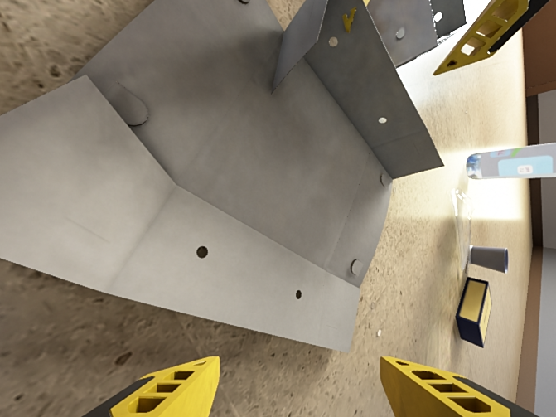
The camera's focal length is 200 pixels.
How much depth separates pixel (52, 332) from the small box at (472, 317)?
1: 30 inches
2: 17 inches
Answer: 2
Guess how far pixel (201, 104) is from the lens.
1: 25 inches
2: 6 inches
3: 12 inches
4: 3 inches
Answer: 2
I want to know how far the clear water bottle at (481, 165) is from the small box at (472, 317).
1: 17 inches
2: 28 inches
3: 11 inches
Answer: 1
Depth ordering question: pixel (37, 409) in front of pixel (491, 162) relative to the camera?
1: No
2: Yes
Answer: 2
The grey cup at (480, 253) from pixel (52, 332), distance?
1: 59 inches
2: 36 inches
Answer: 2
Camera-wise, pixel (481, 209) or the clear water bottle at (481, 165), which is closer?
1: pixel (481, 209)
2: the clear water bottle at (481, 165)
Answer: 2
Depth ordering question: the grey cup at (480, 253) in front of pixel (512, 209) relative to the camera?
1: Yes
2: No
Answer: 1
How far away does pixel (11, 8) sit from the point where this was shot?
1: 3 inches
2: 2 inches
3: 4 inches
Answer: 3
